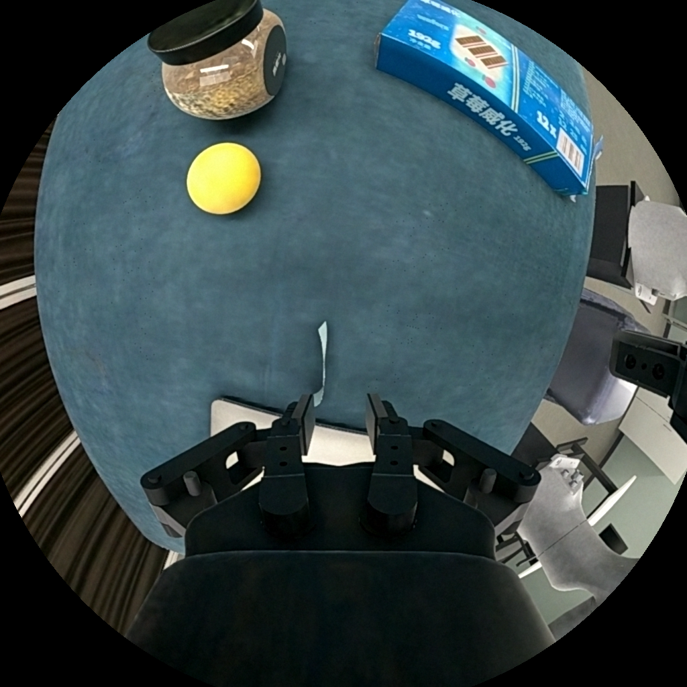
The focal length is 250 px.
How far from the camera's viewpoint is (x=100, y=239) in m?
0.149

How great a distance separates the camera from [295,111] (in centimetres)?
13.3

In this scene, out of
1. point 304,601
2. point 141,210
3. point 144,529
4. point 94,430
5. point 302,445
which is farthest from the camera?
point 144,529

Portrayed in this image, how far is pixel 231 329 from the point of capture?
19.6cm

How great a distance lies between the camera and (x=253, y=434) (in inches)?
3.94

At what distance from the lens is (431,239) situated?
7.06 inches

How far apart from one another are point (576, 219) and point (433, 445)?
0.970 feet

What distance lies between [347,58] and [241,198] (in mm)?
163

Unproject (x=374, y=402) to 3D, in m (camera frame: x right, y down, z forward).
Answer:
(0.017, 0.032, 0.134)

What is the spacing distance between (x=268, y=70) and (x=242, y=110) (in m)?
0.033

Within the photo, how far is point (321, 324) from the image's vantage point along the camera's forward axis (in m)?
0.200

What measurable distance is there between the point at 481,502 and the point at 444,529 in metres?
0.023

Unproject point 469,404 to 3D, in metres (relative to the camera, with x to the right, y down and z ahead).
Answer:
(0.135, 0.065, 0.244)

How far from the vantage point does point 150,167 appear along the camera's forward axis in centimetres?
13.4

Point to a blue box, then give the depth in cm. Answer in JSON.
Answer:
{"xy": [540, 143], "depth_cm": 11.3}

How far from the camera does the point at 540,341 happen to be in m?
0.223

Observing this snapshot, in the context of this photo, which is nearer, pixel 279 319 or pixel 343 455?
pixel 279 319

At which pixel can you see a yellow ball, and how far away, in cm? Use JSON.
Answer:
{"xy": [215, 177], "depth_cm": 11.0}

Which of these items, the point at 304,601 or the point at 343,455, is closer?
the point at 304,601
